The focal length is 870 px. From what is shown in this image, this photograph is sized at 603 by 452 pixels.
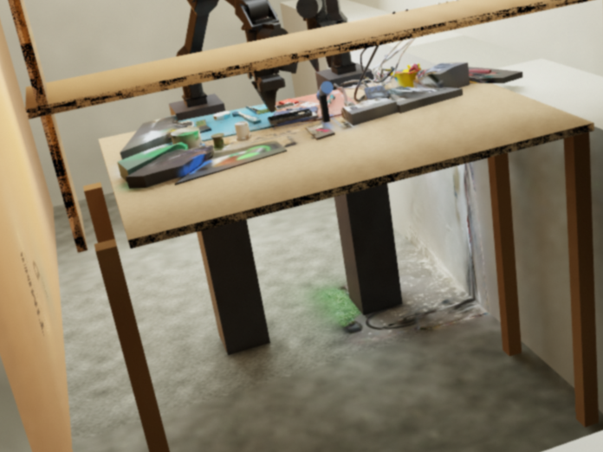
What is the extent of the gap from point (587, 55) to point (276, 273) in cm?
143.9

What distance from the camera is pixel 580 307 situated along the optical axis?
6.636ft

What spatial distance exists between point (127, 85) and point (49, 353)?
1.181 metres

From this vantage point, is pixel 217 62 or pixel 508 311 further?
pixel 508 311

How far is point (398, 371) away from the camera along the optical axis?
2520 millimetres

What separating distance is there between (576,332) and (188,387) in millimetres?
1165

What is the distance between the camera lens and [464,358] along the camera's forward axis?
252.6 cm

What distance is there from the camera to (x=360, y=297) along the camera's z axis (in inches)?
111.12

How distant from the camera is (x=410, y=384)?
2.451 meters

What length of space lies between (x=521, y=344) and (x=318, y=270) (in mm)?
911

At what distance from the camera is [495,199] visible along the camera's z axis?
232.1 centimetres

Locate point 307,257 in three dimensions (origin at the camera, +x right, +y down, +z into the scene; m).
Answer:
(0.022, 0.121, 3.334)

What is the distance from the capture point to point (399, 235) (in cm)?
339.0

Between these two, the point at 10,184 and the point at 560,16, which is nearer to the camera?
the point at 560,16

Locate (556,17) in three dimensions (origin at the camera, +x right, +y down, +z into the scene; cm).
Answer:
(71.5, -58.4, 238.4)

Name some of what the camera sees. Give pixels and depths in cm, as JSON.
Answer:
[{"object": "dark grey block", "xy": [455, 70], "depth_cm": 221.6}]

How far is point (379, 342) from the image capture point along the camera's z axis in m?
2.682

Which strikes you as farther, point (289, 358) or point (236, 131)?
point (289, 358)
